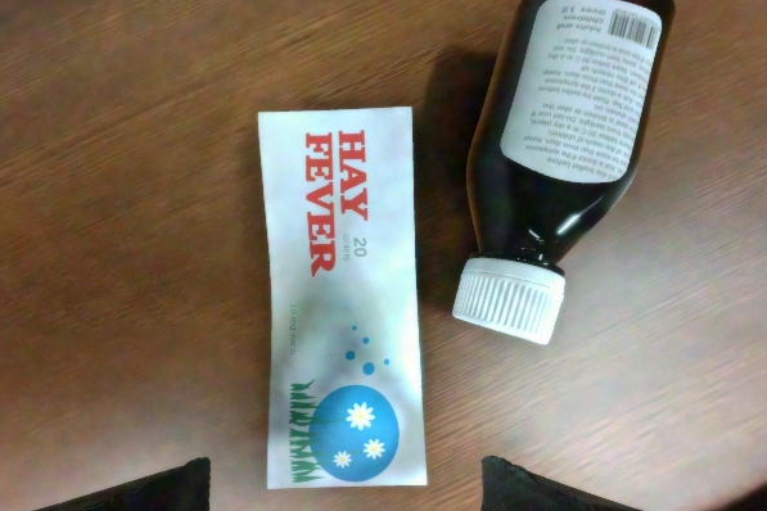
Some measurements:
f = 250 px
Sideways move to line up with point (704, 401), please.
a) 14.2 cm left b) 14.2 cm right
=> b
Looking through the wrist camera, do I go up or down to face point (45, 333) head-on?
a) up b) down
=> a
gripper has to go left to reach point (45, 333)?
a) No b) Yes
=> b
